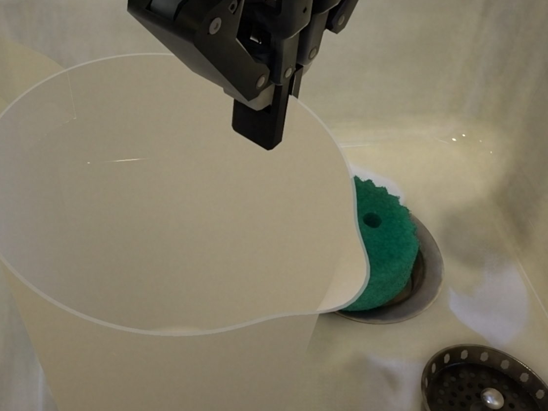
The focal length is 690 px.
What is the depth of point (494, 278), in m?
0.506
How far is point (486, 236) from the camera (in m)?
0.532
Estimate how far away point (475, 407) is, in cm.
42.0
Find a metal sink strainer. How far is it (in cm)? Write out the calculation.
Location: (467, 392)
Opposite edges: (420, 383), (545, 383)
Size in pixels = 545 - 420 = 125 px
Actual size ≈ 7.8 cm
Distance = focal length × actual size / size in pixels = 690 × 7.8 / 125 = 43.1 cm
